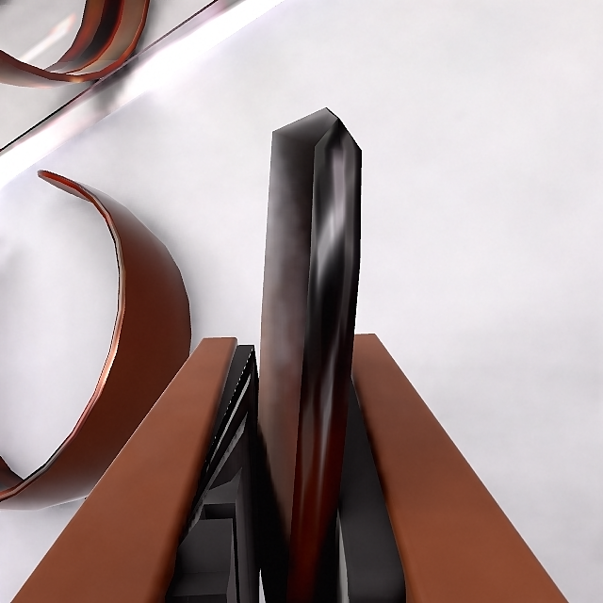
Q1. Nearer to camera: the spot at pixel (x=98, y=399), or the headband located at (x=300, y=232)?
A1. the headband located at (x=300, y=232)

Q2. Camera-wise, the spot at pixel (x=301, y=558) or the spot at pixel (x=577, y=562), which is closer?
A2. the spot at pixel (x=301, y=558)

Q3. Give me the depth of the spot at pixel (x=257, y=40).
A3. 237 millimeters

Q4. closest to cam between the spot at pixel (x=279, y=93) and the spot at pixel (x=560, y=40)?
A4. the spot at pixel (x=560, y=40)

Q5. how far the headband located at (x=300, y=232) from the spot at pixel (x=577, y=562)
A5. 162 millimeters

Q6. Camera-to-spot at pixel (x=254, y=147) range?
A6. 223 millimeters

Q7. Not the pixel distance, the real one: how far is the spot at pixel (x=301, y=558) from the spot at pixel (x=98, y=399)?
A7. 152 millimeters

